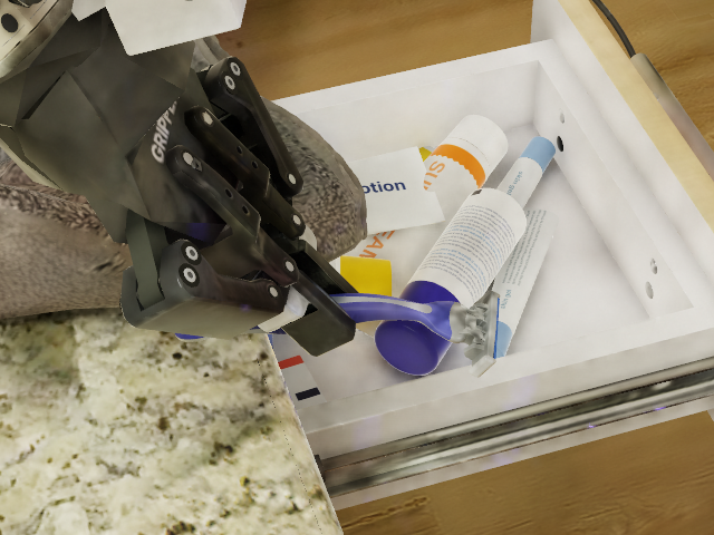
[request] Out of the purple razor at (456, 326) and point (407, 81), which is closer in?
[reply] purple razor at (456, 326)
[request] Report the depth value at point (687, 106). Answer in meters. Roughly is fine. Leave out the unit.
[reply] 2.15
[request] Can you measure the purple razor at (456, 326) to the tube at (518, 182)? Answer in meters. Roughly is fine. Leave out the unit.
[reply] 0.36
